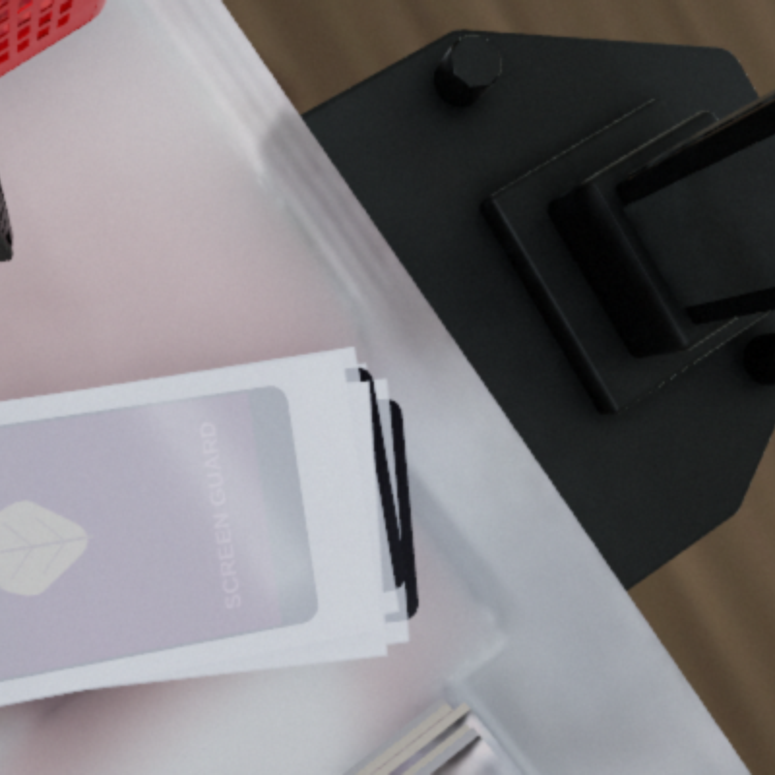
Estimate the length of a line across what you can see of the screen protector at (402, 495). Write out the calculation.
True size ≈ 7.1 cm
Opposite edges: (395, 403), (413, 615)
Size in the image = sqrt((413 - 395)^2 + (615 - 403)^2) = 213 px
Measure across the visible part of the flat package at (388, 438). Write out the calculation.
True size ≈ 4.5 cm
Opposite edges: (380, 380), (399, 512)
Size in the image = sqrt((399 - 380)^2 + (512 - 380)^2) = 133 px
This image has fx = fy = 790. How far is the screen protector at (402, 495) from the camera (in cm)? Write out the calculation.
Depth = focal length * true size / size in the image = 790 * 7.1 / 213 = 26.3 cm
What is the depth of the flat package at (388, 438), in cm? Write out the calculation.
Depth = focal length * true size / size in the image = 790 * 4.5 / 133 = 26.7 cm
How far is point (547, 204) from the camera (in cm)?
77.1
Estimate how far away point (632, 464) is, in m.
0.803
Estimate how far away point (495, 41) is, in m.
0.803
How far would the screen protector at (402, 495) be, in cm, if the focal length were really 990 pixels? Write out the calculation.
Depth = focal length * true size / size in the image = 990 * 7.1 / 213 = 33.0 cm
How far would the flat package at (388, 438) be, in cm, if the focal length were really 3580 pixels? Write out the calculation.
Depth = focal length * true size / size in the image = 3580 * 4.5 / 133 = 121.1 cm
